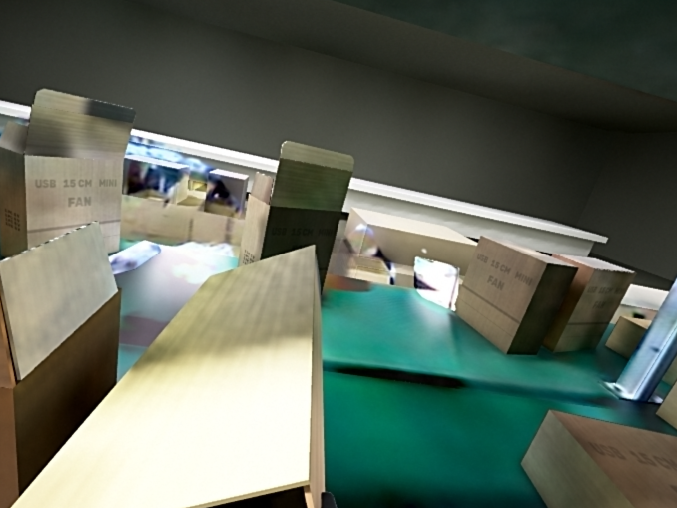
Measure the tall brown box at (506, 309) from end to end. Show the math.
True size ≈ 24.5 cm
Opposite edges: (493, 343), (531, 248)
Size in pixels = √((531 - 493)² + (343 - 248)²) = 102 px
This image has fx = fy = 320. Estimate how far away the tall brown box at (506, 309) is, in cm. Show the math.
Distance = focal length · true size / size in pixels = 320 · 24.5 / 102 = 76.9 cm
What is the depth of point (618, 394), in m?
0.661
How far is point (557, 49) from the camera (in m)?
0.421
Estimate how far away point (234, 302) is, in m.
0.194
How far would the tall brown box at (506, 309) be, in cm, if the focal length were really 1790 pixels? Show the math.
Distance = focal length · true size / size in pixels = 1790 · 24.5 / 102 = 430.0 cm
